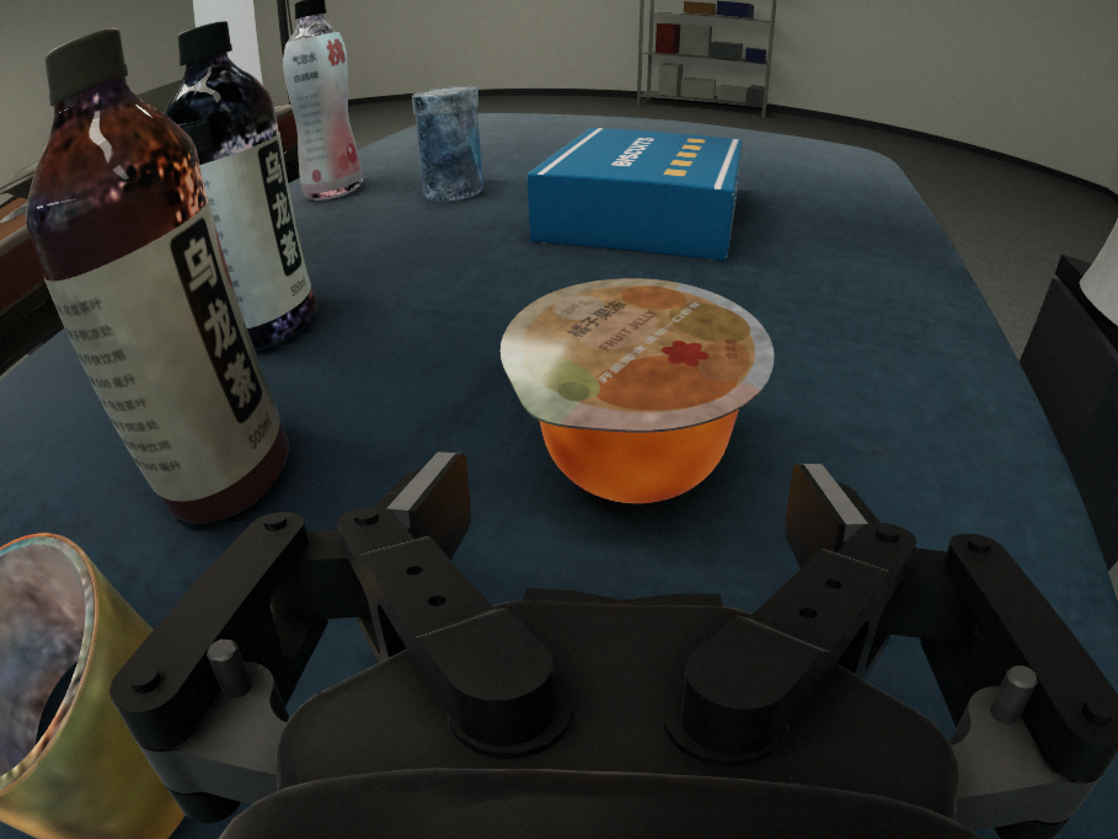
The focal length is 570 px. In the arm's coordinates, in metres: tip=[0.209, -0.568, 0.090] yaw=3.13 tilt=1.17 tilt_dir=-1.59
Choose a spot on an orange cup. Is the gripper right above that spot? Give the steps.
Orange cup: at (646, 402)
Where the gripper would land: (626, 574)
Error right in the picture ≈ 0.004 m
Error up in the picture ≈ 0.020 m
Picture right, in the arm's axes = (cos(yaw), sin(yaw)) = (cos(3.13), sin(3.13)) = (-1.000, 0.012)
Picture up, in the arm's axes = (-sin(yaw), cos(yaw)) = (-0.012, -1.000)
Move = error right × picture right + error up × picture up = 0.004 × (-1.000, 0.012) + 0.020 × (-0.012, -1.000) = (-0.004, -0.020) m
Goal = tip + move = (0.209, -0.568) + (-0.004, -0.020) = (0.205, -0.588) m
Distance to move = √((-0.004)² + (-0.020)²) = 0.02040 m
Lined up (within 0.02 m)? 0.02040 ≥ 0.02, so no
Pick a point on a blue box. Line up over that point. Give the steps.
Blue box: at (593, 180)
Where the gripper would land: (626, 574)
Error right in the picture ≈ -0.030 m
Error up in the picture ≈ 0.257 m
Picture right, in the arm's axes = (cos(yaw), sin(yaw)) = (cos(3.13), sin(3.13)) = (-1.000, 0.012)
Picture up, in the arm's axes = (-sin(yaw), cos(yaw)) = (-0.012, -1.000)
Move = error right × picture right + error up × picture up = -0.030 × (-1.000, 0.012) + 0.257 × (-0.012, -1.000) = (0.027, -0.257) m
Goal = tip + move = (0.209, -0.568) + (0.027, -0.257) = (0.236, -0.825) m
Distance to move = √(0.027² + (-0.257)²) = 0.258 m
Lined up before moving (within 0.02 m)? 0.258 ≥ 0.02, so no
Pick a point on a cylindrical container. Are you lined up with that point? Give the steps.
Cylindrical container: at (463, 174)
Where the gripper would land: (626, 574)
Error right in the picture ≈ -0.151 m
Error up in the picture ≈ 0.365 m
Picture right, in the arm's axes = (cos(yaw), sin(yaw)) = (cos(3.13), sin(3.13)) = (-1.000, 0.012)
Picture up, in the arm's axes = (-sin(yaw), cos(yaw)) = (-0.012, -1.000)
Move = error right × picture right + error up × picture up = -0.151 × (-1.000, 0.012) + 0.365 × (-0.012, -1.000) = (0.147, -0.367) m
Goal = tip + move = (0.209, -0.568) + (0.147, -0.367) = (0.356, -0.935) m
Distance to move = √(0.147² + (-0.367)²) = 0.395 m
Lined up (within 0.02 m)? 0.395 ≥ 0.02, so no
